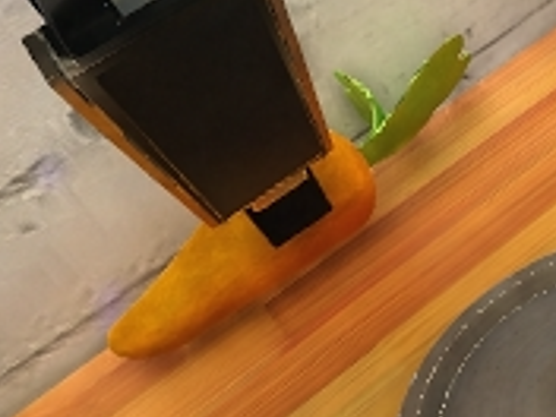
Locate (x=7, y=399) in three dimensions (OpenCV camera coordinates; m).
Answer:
(-0.095, 0.072, 0.257)

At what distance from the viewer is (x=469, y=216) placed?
19.3 cm

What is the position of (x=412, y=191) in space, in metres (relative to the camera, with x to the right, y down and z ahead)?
(0.050, -0.007, 0.229)

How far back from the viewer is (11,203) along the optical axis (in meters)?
0.247

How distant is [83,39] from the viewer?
94 millimetres

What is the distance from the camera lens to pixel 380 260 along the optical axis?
202mm

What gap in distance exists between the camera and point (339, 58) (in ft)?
0.862

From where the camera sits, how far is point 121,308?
261 mm

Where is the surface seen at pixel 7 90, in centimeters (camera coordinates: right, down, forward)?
(-8.3, -3.6, 24.0)

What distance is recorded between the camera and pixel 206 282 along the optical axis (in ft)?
0.709

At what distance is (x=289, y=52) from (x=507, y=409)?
8.0 cm

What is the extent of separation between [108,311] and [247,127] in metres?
0.162

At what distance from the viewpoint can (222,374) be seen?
199 millimetres

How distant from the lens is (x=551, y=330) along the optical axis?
0.129m
